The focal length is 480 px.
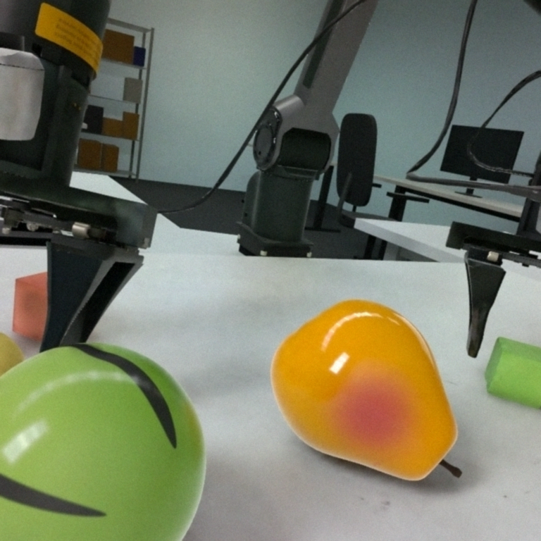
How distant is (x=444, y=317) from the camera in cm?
49.9

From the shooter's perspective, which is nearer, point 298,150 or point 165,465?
point 165,465

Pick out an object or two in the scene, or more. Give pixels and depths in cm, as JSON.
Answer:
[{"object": "orange toy fruit", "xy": [372, 384], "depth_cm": 20.2}]

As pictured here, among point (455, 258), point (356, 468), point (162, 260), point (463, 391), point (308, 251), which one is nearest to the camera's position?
point (356, 468)

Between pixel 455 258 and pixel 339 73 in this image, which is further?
pixel 455 258

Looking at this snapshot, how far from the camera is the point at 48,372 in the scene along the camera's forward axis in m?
0.132

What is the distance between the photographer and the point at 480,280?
32.8 cm

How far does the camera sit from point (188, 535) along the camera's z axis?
180 mm

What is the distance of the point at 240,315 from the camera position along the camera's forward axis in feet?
1.317

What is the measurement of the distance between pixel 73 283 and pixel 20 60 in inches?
3.51

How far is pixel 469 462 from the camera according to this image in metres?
0.259

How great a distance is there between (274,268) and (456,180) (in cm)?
30.3

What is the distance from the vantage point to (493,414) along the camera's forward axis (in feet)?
1.035

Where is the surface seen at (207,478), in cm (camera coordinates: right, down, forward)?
(-2.8, 9.1, 21.1)

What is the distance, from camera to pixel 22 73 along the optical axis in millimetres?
136

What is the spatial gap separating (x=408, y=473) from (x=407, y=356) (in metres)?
0.052

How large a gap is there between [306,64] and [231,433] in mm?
464

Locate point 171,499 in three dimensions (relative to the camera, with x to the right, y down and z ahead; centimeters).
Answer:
(-2.7, 6.2, 13.0)
